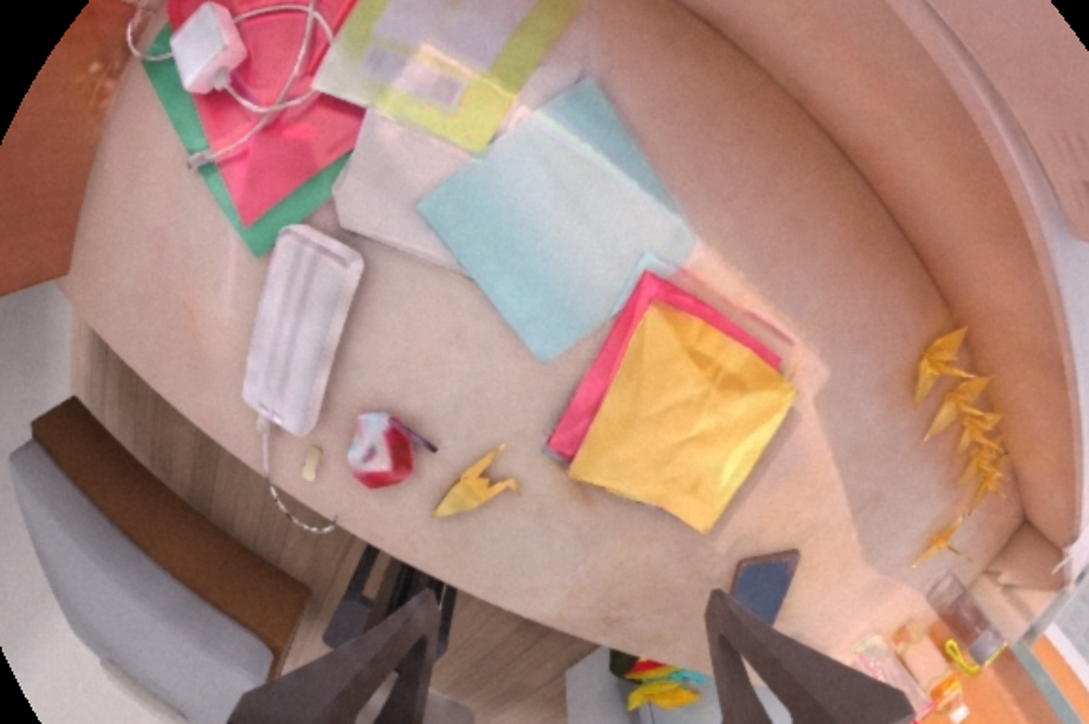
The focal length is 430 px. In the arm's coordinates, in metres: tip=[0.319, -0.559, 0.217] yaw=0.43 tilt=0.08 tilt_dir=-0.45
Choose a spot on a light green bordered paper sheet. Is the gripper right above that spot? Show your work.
Light green bordered paper sheet: pixel (433, 10)
Going straight down, the gripper lands at: (557, 380)
Error right in the image ≈ -0.086 m
Error up in the image ≈ 0.279 m
Image right, in the arm's axes = (cos(yaw), sin(yaw)) = (cos(0.43), sin(0.43)) = (0.909, 0.417)
Image up, in the arm's axes = (-sin(yaw), cos(yaw)) = (-0.417, 0.909)
Move = error right · image right + error up · image up = -0.086 · (0.909, 0.417) + 0.279 · (-0.417, 0.909) = (-0.195, 0.218) m
Goal = tip + move = (0.319, -0.559) + (-0.195, 0.218) = (0.124, -0.341) m
Length of the move = √((-0.195)² + 0.218²) = 0.292 m
Lined up (within 0.02 m)? 0.292 ≥ 0.02, so no
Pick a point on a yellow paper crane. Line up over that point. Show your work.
Yellow paper crane: pixel (461, 498)
Going straight down, the gripper lands at: (557, 380)
Error right in the image ≈ -0.081 m
Error up in the image ≈ -0.098 m
Image right, in the arm's axes = (cos(yaw), sin(yaw)) = (cos(0.43), sin(0.43)) = (0.909, 0.417)
Image up, in the arm's axes = (-sin(yaw), cos(yaw)) = (-0.417, 0.909)
Move = error right · image right + error up · image up = -0.081 · (0.909, 0.417) + (-0.098) · (-0.417, 0.909) = (-0.033, -0.123) m
Goal = tip + move = (0.319, -0.559) + (-0.033, -0.123) = (0.286, -0.682) m
Length of the move = √((-0.033)² + (-0.123)²) = 0.127 m
Lined up to begin with (within 0.02 m)? 0.127 ≥ 0.02, so no
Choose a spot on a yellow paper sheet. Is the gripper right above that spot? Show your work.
Yellow paper sheet: pixel (687, 376)
Going straight down, the gripper lands at: (557, 380)
Error right in the image ≈ 0.095 m
Error up in the image ≈ 0.008 m
Image right, in the arm's axes = (cos(yaw), sin(yaw)) = (cos(0.43), sin(0.43)) = (0.909, 0.417)
Image up, in the arm's axes = (-sin(yaw), cos(yaw)) = (-0.417, 0.909)
Move = error right · image right + error up · image up = 0.095 · (0.909, 0.417) + 0.008 · (-0.417, 0.909) = (0.083, 0.047) m
Goal = tip + move = (0.319, -0.559) + (0.083, 0.047) = (0.402, -0.512) m
Length of the move = √(0.083² + 0.047²) = 0.095 m
Lined up (within 0.02 m)? 0.095 ≥ 0.02, so no
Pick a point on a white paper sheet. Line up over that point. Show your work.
White paper sheet: pixel (391, 161)
Going straight down, the gripper lands at: (557, 380)
Error right in the image ≈ -0.113 m
Error up in the image ≈ 0.165 m
Image right, in the arm's axes = (cos(yaw), sin(yaw)) = (cos(0.43), sin(0.43)) = (0.909, 0.417)
Image up, in the arm's axes = (-sin(yaw), cos(yaw)) = (-0.417, 0.909)
Move = error right · image right + error up · image up = -0.113 · (0.909, 0.417) + 0.165 · (-0.417, 0.909) = (-0.172, 0.103) m
Goal = tip + move = (0.319, -0.559) + (-0.172, 0.103) = (0.147, -0.456) m
Length of the move = √((-0.172)² + 0.103²) = 0.200 m
Lined up to begin with (within 0.02 m)? 0.200 ≥ 0.02, so no
